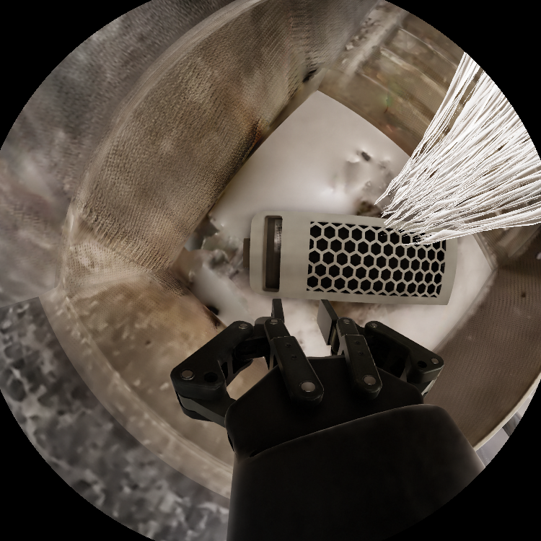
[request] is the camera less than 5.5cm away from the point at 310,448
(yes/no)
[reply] yes
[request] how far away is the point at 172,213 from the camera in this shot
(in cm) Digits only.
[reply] 19.7
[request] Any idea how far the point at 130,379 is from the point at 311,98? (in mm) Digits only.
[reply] 368
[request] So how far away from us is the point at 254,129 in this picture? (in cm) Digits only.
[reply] 18.8
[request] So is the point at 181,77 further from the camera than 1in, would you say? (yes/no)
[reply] yes
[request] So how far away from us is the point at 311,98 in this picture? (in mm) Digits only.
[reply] 195
